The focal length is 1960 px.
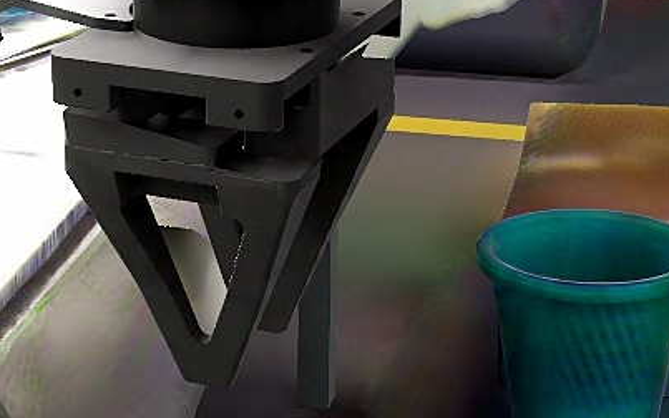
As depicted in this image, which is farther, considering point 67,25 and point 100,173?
point 67,25

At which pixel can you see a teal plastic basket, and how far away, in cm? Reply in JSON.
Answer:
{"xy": [596, 266], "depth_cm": 241.1}

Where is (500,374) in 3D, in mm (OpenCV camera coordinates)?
(212, 211, 2509)

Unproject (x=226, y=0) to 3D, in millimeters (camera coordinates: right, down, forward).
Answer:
(-28, -54, 508)

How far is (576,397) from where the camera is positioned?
7.411 ft

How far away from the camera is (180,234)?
952mm

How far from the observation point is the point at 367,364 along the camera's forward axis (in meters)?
2.56

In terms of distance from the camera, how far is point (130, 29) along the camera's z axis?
1.726 ft

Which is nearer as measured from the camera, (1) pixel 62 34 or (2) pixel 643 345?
(1) pixel 62 34

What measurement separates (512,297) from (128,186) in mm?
1745

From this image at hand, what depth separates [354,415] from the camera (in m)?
2.43

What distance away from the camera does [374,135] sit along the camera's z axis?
1.851 ft

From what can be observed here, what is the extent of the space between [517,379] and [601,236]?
8.79 inches

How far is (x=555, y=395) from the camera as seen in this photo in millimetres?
2268

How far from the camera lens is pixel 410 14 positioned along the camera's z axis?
150.8 centimetres

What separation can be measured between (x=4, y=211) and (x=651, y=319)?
4.764 feet

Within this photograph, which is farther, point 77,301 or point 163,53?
point 77,301

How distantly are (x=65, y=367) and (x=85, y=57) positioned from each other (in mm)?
331
